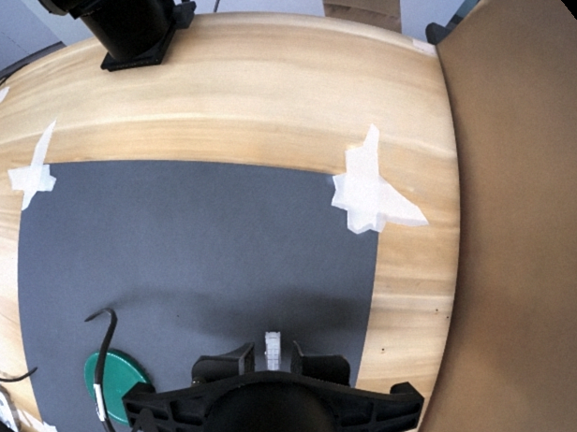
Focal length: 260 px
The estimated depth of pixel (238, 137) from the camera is 8.3 inches.
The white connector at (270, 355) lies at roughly 6.7 inches from the camera.
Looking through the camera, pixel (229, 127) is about 8.3 inches away.
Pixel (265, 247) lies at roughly 7.8 inches from the camera.
